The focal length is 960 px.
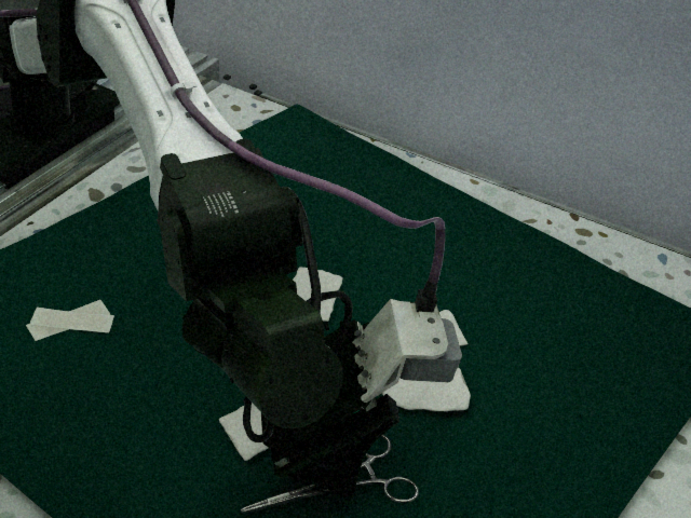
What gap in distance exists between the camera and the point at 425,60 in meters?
1.148

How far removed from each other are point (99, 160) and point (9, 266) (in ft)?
0.688

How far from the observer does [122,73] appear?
26.30 inches

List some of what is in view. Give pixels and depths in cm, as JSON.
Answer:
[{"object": "silver surgical clamp", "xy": [284, 496], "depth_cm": 74.9}, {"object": "white strip", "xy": [50, 319], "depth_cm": 87.5}]

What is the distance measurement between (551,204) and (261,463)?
0.515 m

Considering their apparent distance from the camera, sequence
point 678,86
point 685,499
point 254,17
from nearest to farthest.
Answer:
1. point 685,499
2. point 678,86
3. point 254,17

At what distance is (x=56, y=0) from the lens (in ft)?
2.298

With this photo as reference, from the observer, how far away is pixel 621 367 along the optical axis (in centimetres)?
90.7

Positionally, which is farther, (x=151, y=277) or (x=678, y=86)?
(x=678, y=86)

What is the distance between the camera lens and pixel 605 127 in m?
1.082

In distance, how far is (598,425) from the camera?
0.847 metres

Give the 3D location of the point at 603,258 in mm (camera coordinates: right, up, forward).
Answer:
(280, 1, 1044)

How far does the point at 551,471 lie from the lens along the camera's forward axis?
0.802 metres

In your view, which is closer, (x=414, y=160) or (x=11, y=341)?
(x=11, y=341)

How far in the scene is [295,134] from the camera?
3.830 feet

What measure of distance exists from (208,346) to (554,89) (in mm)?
616

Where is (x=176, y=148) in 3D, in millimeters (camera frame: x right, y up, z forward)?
(-109, 71, 619)

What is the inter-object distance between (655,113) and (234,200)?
61.1 centimetres
